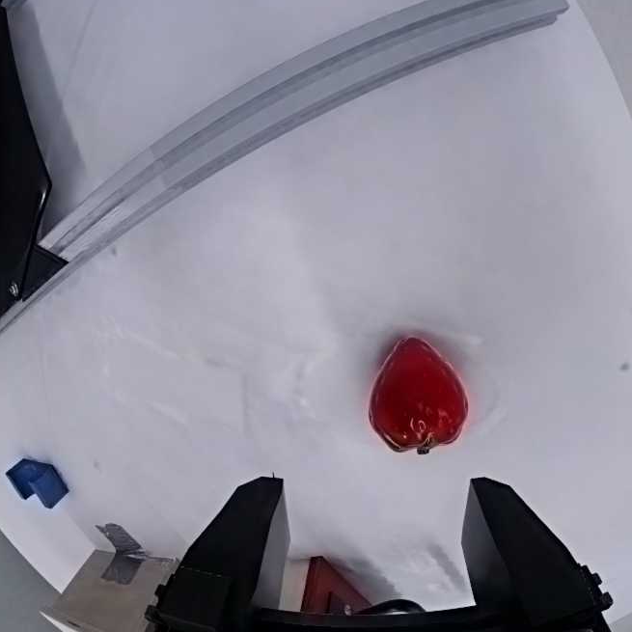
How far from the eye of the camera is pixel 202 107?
13.7cm

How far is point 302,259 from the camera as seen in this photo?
5.93 inches

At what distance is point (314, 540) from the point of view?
20.9cm

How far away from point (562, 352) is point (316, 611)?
20.2 centimetres

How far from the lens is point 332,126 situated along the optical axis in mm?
131

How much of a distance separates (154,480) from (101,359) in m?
0.090

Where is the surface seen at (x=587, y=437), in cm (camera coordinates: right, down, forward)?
(14.4, 7.5, 15.6)

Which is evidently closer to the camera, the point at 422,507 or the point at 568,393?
the point at 568,393

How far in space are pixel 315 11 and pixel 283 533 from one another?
7.43 inches

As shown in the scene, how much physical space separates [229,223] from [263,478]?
0.104 m

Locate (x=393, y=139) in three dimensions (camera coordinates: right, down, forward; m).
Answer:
(0.029, -0.069, 0.128)

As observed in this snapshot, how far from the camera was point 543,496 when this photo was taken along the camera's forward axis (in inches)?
6.79

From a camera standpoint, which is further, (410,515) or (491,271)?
(410,515)

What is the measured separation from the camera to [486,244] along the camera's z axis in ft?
0.442

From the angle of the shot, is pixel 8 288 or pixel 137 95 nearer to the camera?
pixel 137 95

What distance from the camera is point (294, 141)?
0.135 m

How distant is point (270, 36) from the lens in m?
0.122
